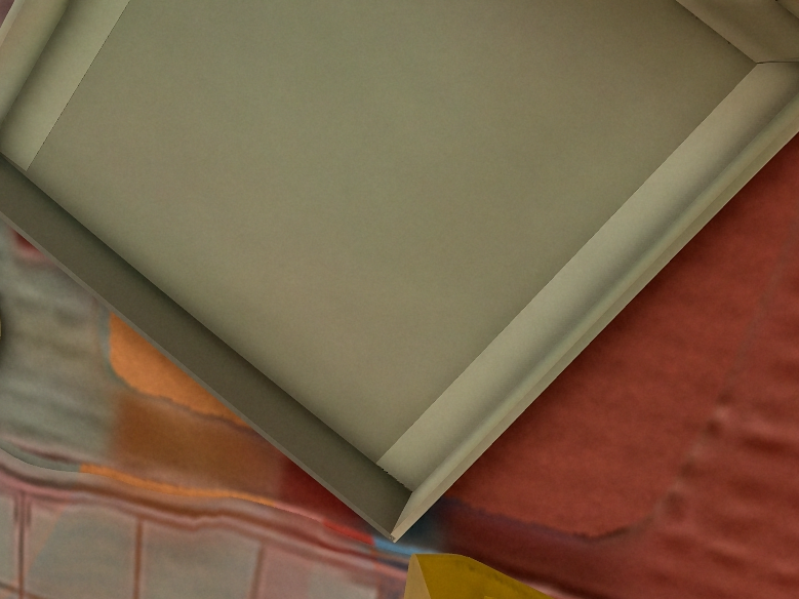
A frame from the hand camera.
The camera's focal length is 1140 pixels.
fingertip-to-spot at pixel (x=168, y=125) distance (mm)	142
